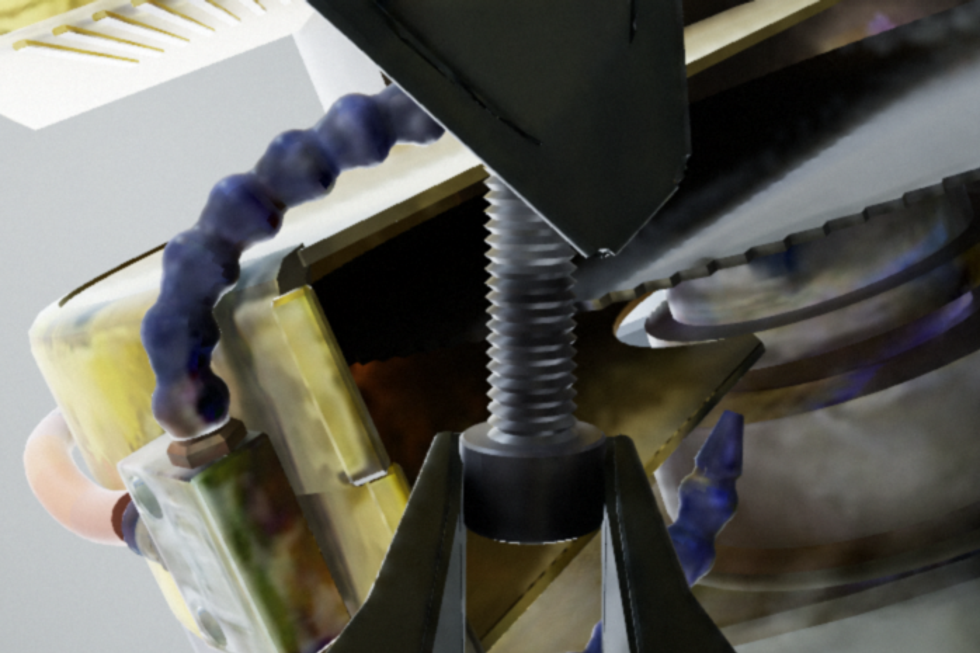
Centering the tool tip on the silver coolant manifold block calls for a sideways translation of 5.8 centimeters to the left.
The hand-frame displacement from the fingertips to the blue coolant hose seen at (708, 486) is 4.3 centimeters to the right, 10.0 centimeters down and 14.4 centimeters forward.
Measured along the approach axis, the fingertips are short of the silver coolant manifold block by 9.3 centimeters.
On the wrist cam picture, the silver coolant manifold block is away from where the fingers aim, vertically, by 7.8 centimeters down.
